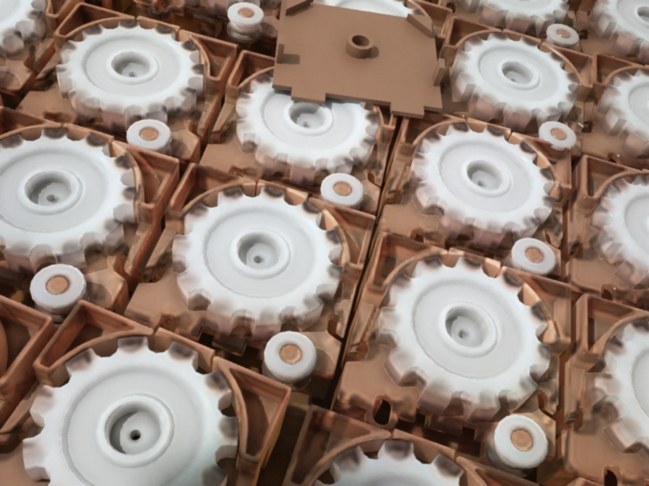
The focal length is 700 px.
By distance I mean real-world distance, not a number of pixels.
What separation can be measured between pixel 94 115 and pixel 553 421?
0.534 feet

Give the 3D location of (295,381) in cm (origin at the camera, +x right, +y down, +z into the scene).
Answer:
(-0.7, 3.4, 17.3)

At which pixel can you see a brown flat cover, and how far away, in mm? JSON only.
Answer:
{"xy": [391, 43], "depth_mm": 249}

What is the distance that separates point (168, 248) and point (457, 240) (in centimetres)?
8.7

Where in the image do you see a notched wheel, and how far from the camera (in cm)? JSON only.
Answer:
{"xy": [90, 447], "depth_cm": 15.2}

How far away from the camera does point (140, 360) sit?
6.49 inches

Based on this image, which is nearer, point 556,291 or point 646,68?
point 556,291

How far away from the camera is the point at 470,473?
0.161m

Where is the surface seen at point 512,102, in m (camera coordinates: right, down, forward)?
(0.066, -0.050, 0.245)

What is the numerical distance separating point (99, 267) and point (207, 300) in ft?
0.104

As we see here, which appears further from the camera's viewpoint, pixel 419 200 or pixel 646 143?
pixel 646 143

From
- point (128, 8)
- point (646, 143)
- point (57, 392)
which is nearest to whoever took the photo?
point (57, 392)

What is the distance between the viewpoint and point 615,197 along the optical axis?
22.6cm

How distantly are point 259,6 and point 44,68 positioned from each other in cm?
8.2

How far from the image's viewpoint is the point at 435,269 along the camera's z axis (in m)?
0.195

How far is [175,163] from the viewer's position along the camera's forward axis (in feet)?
0.667

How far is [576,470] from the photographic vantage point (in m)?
0.175

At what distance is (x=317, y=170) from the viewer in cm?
21.8

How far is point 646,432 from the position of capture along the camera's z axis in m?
0.175
